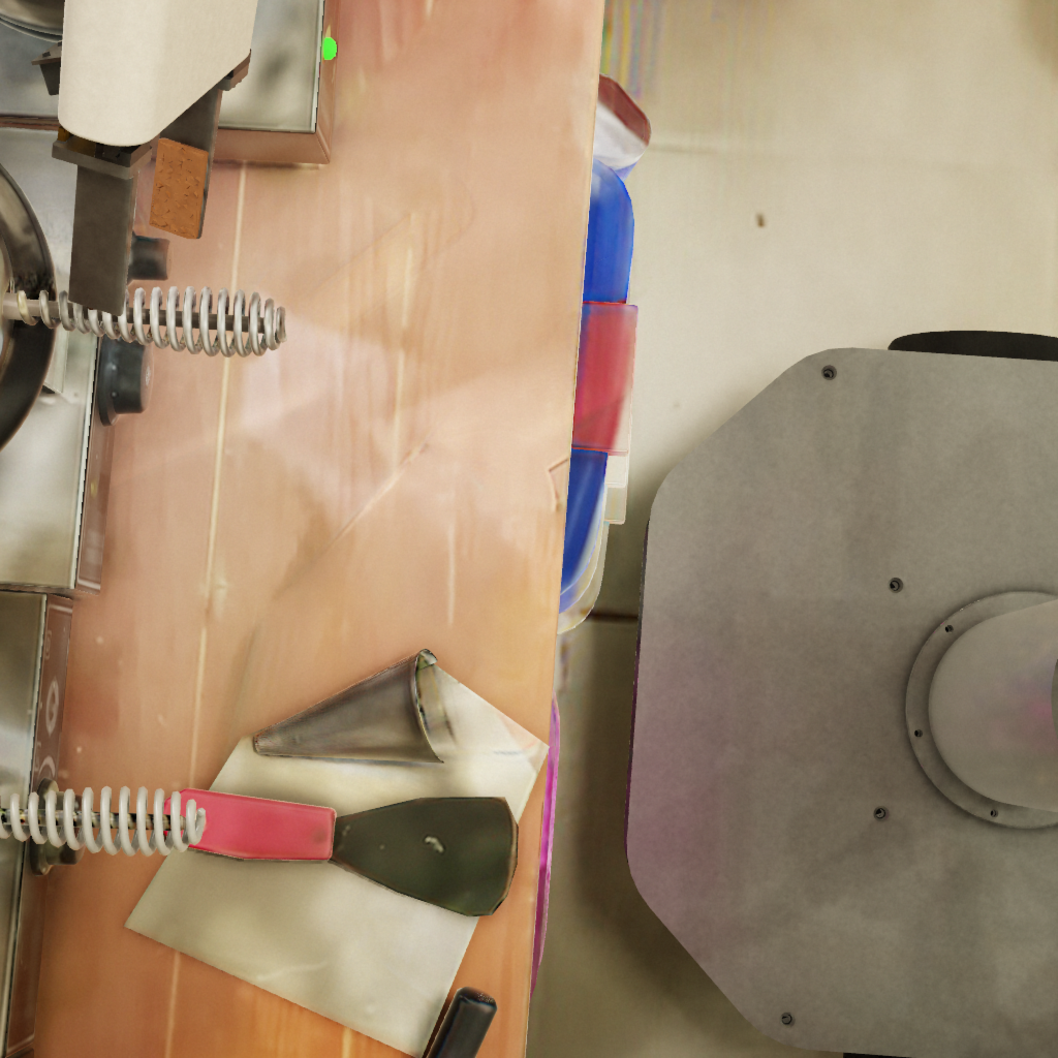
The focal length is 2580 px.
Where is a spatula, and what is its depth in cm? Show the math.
Position in the image: (462, 873)
Endpoints: (194, 848), (517, 857)
Size in the image = √((517 - 194)² + (857 - 848)²) = 323 px
Physical size ≈ 18.3 cm
Depth = focal length · physical size / size in the image = 2580 · 18.3 / 323 = 146.2 cm
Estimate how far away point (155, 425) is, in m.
1.50
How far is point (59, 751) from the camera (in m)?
1.45
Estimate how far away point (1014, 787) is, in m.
1.83
